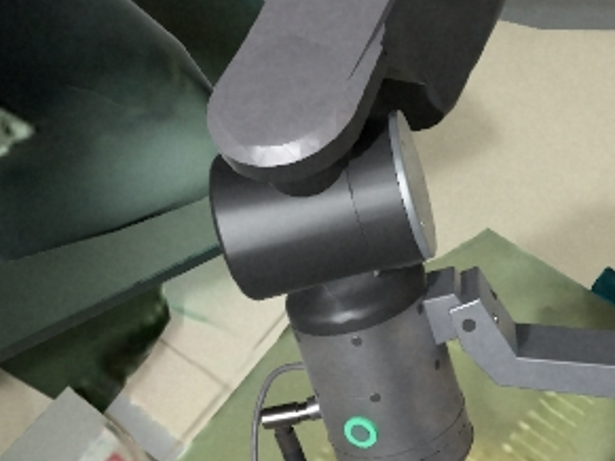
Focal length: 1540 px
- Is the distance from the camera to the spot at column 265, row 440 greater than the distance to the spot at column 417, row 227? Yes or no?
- Yes.
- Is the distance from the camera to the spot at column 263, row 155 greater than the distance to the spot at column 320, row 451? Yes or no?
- No.
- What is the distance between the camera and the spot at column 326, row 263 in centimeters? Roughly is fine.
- The spot at column 326, row 263 sits about 57 cm away.
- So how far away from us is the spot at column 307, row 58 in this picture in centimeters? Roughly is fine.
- It's roughly 56 cm from the lens.
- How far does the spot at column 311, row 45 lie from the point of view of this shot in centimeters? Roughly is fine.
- 56 cm.
